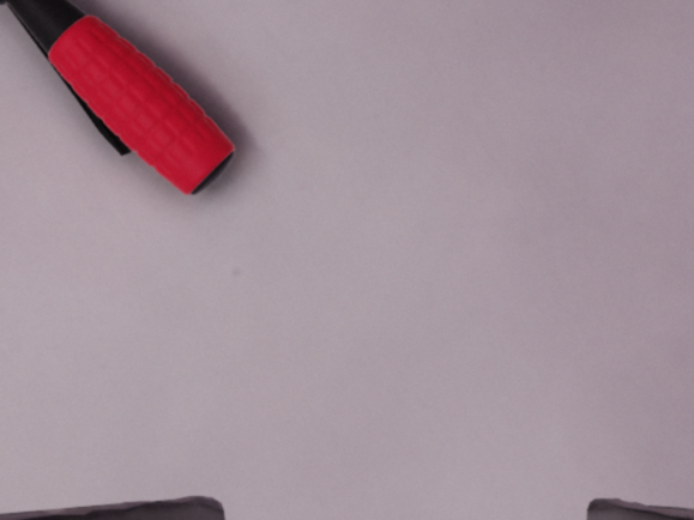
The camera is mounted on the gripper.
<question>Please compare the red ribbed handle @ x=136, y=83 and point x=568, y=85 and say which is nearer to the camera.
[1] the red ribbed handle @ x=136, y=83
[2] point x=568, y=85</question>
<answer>[1]</answer>
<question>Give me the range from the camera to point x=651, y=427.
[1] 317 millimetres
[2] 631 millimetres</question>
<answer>[1]</answer>
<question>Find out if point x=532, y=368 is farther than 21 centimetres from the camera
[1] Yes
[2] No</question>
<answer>[1]</answer>
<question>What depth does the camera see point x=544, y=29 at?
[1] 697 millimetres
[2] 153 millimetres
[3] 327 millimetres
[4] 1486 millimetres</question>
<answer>[3]</answer>
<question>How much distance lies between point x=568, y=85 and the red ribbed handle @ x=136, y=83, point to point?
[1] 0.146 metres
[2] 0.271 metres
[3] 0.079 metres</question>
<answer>[1]</answer>
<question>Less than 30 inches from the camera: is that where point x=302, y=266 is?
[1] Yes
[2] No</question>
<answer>[1]</answer>
